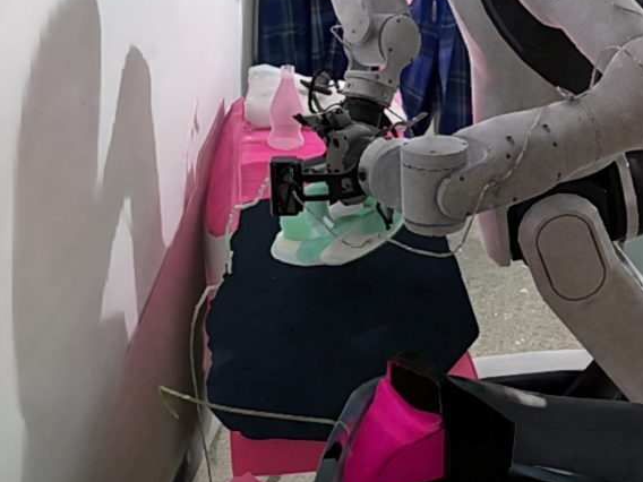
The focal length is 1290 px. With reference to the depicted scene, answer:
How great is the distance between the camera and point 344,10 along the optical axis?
189.8 cm

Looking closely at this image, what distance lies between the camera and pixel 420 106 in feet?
9.507

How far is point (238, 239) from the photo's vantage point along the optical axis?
206.5 cm

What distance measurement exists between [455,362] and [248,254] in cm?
44.2

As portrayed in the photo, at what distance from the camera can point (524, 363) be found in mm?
2536

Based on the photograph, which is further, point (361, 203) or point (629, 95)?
point (361, 203)

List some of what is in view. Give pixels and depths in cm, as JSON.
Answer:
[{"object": "translucent pink bottle", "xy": [283, 99], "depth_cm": 239.0}, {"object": "magenta cloth", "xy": [385, 454], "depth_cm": 129.0}]

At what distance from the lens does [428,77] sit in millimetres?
2873

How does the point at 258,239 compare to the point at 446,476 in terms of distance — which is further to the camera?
the point at 258,239

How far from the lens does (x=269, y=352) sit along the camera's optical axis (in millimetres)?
1742

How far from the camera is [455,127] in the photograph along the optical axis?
290.0 cm

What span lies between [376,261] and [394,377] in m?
0.657

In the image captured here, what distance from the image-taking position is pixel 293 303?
6.128 feet

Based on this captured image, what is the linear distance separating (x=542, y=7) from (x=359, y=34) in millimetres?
291

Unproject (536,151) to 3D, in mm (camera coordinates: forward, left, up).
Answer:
(1426, -239, 100)

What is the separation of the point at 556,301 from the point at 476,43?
451 millimetres

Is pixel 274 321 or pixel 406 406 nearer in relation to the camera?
pixel 406 406

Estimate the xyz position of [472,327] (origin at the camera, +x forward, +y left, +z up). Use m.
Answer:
(1.806, -0.212, -0.122)
